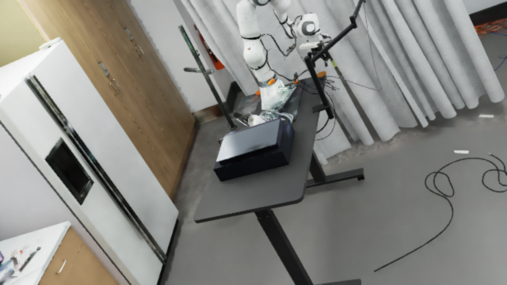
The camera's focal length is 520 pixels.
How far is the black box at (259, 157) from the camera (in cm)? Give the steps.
Actual size ~ 46.4 cm
Opposite edges: (221, 181), (294, 136)
Size in pixels = sqrt((294 - 221)**2 + (181 - 136)**2) = 86 px
Distance = focal length * actual size / size in pixels = 520 * 46.4 / 86 = 280.6 cm
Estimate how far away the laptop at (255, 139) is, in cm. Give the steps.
Actual size ~ 35.1 cm
Opposite edges: (219, 151), (281, 132)
Size in pixels = sqrt((281 - 219)**2 + (151 - 132)**2) = 65 px
Distance = focal length * actual size / size in pixels = 520 * 35.1 / 65 = 280.8 cm
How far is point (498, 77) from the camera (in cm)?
396.1
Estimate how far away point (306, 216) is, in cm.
363.6
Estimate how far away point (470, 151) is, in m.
3.458
